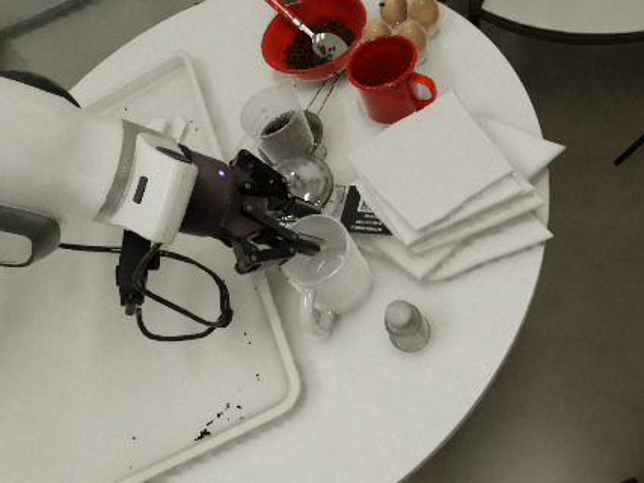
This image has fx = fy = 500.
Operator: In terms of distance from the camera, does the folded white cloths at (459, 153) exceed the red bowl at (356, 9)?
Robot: No.
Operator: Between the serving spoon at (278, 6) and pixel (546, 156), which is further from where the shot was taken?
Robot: The serving spoon at (278, 6) is farther.
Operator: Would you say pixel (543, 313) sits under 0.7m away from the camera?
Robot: No.
